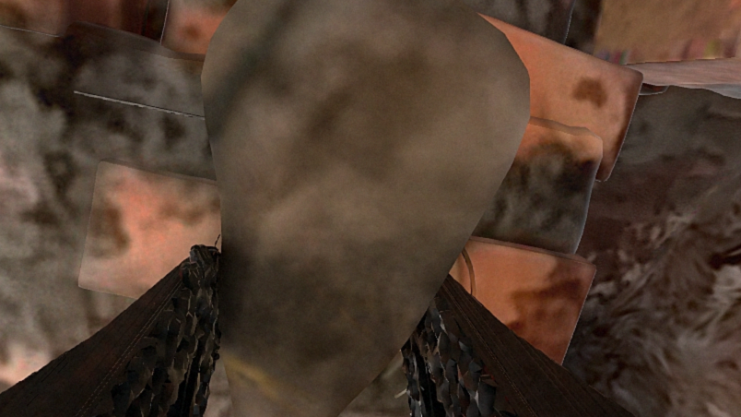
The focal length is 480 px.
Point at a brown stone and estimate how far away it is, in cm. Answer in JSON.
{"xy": [317, 83], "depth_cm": 7.9}
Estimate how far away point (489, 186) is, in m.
0.07
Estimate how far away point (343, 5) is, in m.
0.08
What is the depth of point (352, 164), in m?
0.08
